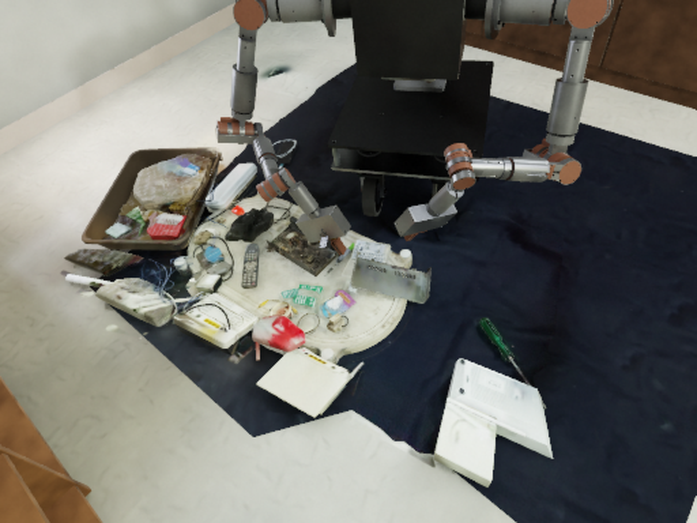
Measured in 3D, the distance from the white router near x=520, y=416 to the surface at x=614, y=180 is 1.05 m.
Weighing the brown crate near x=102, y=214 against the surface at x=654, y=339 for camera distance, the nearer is the surface at x=654, y=339.
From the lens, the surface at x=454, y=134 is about 1.42 m away.
